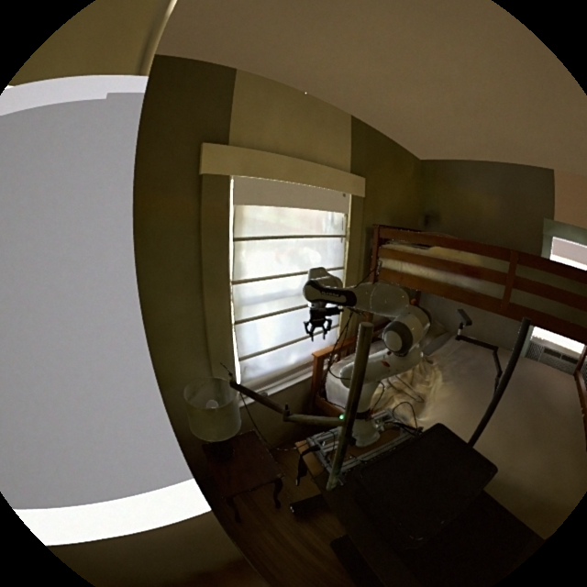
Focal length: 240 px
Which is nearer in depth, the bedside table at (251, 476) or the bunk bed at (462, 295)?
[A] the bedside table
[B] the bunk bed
A
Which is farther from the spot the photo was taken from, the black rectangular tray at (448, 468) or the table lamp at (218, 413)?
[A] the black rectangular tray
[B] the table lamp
B
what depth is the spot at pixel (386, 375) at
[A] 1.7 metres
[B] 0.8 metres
B
